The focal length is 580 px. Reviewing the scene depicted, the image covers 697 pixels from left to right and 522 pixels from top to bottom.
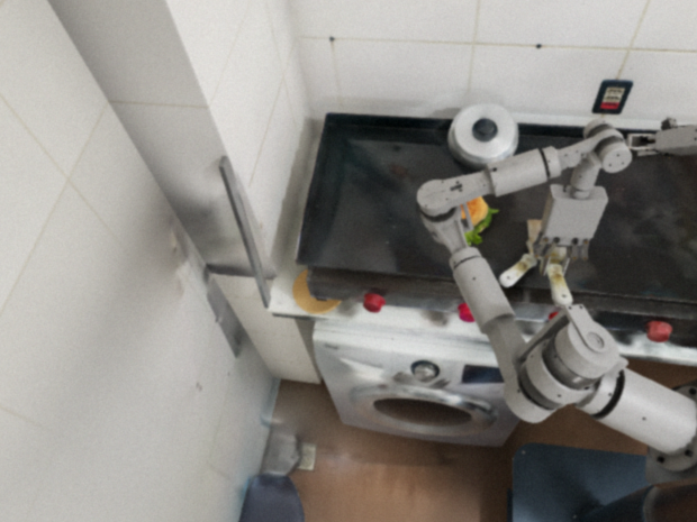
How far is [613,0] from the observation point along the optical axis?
4.169 feet

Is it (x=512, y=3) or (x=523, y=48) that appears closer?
(x=512, y=3)

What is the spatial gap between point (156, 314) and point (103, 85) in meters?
0.526

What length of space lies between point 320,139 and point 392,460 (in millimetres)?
1276

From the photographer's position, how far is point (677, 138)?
1.184 meters

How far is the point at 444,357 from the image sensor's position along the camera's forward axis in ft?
4.801

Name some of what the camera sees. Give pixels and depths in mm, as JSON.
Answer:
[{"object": "round metal lid", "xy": [479, 143], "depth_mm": 1426}, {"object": "white appliance", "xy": [415, 401], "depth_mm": 1677}, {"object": "wall socket", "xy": [619, 91], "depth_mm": 1471}]

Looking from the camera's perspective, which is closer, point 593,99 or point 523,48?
point 523,48

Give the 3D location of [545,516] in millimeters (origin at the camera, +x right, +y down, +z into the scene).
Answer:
(614, 798, 1798)

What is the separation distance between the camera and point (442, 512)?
2058 mm

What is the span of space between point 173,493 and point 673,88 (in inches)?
64.62

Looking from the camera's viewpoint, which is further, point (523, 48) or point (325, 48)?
point (325, 48)

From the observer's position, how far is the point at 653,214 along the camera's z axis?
1356 mm

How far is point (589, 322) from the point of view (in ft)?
2.465

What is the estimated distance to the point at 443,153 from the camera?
1497 millimetres

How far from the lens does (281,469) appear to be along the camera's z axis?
2180mm

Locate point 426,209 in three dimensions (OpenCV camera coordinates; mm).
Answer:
(134, -88, 988)

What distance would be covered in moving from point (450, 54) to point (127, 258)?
0.925 m
